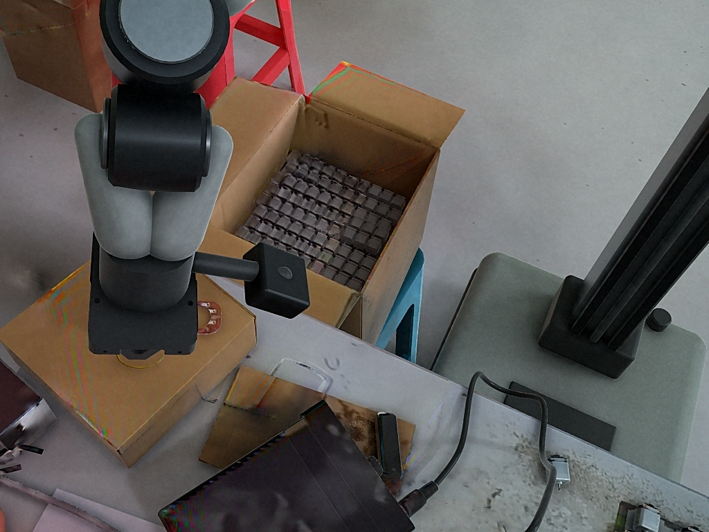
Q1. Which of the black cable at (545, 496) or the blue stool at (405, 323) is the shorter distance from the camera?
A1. That's the black cable.

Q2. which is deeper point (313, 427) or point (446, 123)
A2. Point (446, 123) is deeper.

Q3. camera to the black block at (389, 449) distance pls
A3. 61.3 centimetres.

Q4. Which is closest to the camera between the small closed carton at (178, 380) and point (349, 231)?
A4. Should be the small closed carton at (178, 380).

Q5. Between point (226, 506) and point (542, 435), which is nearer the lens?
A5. The nearer one is point (226, 506).

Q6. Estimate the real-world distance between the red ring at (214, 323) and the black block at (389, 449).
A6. I get 18.1 centimetres.

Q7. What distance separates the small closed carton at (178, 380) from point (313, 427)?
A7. Roughly 12.4 centimetres.

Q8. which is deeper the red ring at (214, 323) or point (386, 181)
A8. I'd go with point (386, 181).

